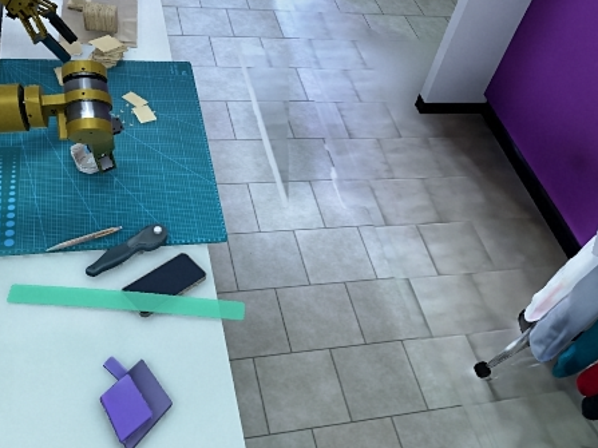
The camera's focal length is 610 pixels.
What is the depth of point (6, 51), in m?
1.46
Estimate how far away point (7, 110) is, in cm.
82.4
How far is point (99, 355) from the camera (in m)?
1.00
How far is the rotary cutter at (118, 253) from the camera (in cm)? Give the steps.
True span ≈ 16.9 cm
Endpoints: (85, 270), (167, 229)
Apparent span = √((167 − 85)² + (270 − 229)²) = 92 px
Depth = focal length × true span ÷ apparent span = 610 × 16.9 ÷ 92 = 112.1 cm
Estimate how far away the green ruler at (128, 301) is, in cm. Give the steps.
True span ≈ 40.6 cm
Endpoints: (9, 292), (244, 310)
Apparent span = √((244 − 9)² + (310 − 292)²) = 236 px
Depth = focal length × true span ÷ apparent span = 610 × 40.6 ÷ 236 = 104.9 cm
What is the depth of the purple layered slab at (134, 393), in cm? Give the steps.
True span ≈ 9.4 cm
Endpoints: (107, 413), (156, 379)
Apparent span = √((156 − 107)² + (413 − 379)²) = 60 px
Depth = focal length × true span ÷ apparent span = 610 × 9.4 ÷ 60 = 95.6 cm
